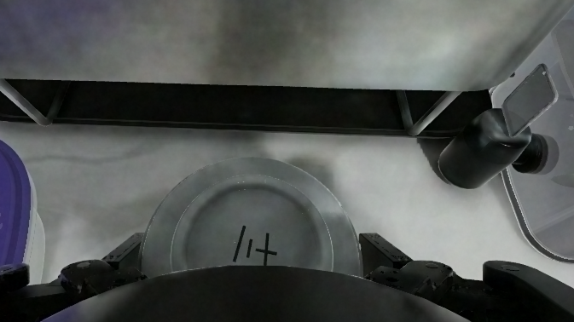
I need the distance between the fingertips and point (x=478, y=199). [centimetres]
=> 15.4 centimetres.
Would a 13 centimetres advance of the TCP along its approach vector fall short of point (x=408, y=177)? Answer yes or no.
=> No.
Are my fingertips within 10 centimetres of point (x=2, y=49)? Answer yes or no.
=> No.
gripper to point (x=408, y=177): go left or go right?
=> Right.
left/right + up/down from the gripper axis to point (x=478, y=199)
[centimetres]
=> Right by 13.9 centimetres, up by 1.0 centimetres.
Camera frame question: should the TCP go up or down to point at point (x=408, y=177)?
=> Up.
